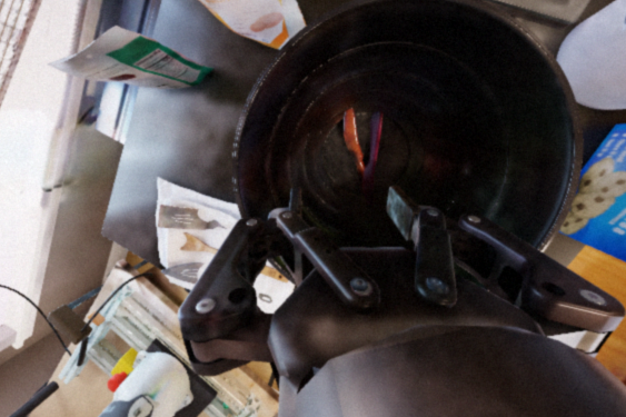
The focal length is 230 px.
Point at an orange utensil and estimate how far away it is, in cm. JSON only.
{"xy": [347, 119], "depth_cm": 41.2}
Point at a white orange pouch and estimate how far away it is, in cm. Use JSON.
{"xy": [252, 8], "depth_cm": 36.1}
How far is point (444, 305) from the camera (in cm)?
7.0
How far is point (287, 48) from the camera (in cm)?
18.9
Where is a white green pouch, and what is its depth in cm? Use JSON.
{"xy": [123, 46], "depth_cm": 31.9}
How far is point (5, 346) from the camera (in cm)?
109.3
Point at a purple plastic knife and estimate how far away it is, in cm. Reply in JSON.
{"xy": [367, 187], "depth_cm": 42.1}
